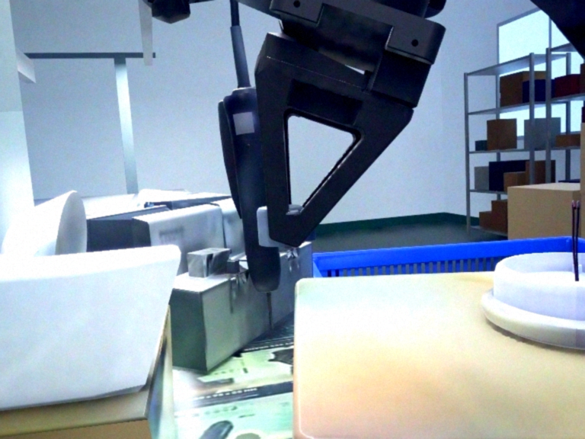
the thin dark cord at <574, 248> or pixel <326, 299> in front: The thin dark cord at <574, 248>
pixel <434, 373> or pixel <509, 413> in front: Pixel <509, 413>
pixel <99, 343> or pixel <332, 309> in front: Pixel <99, 343>
